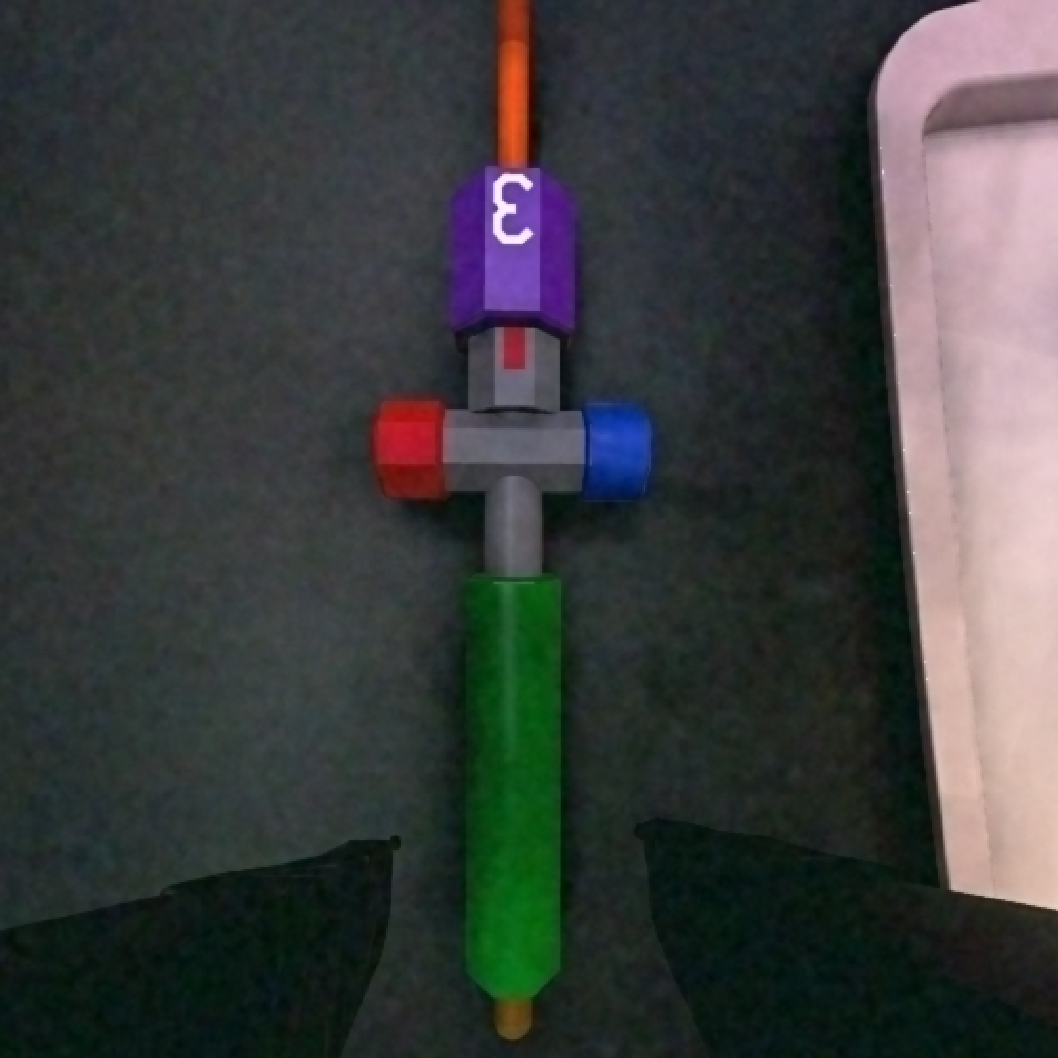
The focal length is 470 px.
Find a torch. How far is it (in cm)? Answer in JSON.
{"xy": [510, 661], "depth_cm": 8.8}
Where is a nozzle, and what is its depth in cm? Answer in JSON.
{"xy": [528, 218], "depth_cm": 8.4}
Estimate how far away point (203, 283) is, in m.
0.107
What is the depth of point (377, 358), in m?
0.108
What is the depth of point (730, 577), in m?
0.110
